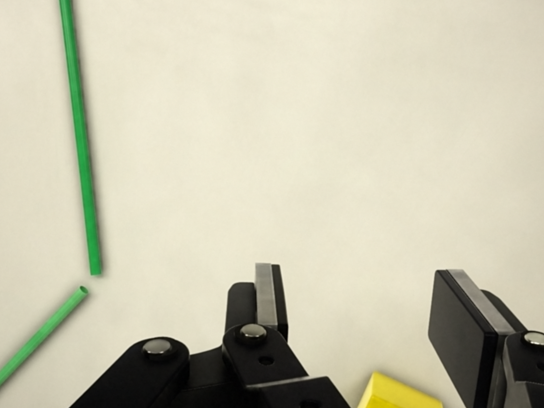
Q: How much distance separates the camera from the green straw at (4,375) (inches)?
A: about 18.2 inches
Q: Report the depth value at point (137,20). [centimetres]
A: about 44.0 centimetres
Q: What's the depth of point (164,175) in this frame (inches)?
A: about 17.3 inches
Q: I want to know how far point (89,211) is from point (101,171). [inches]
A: about 1.2 inches
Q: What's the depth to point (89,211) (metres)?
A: about 0.444 metres
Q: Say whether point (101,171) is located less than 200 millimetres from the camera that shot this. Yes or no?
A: no
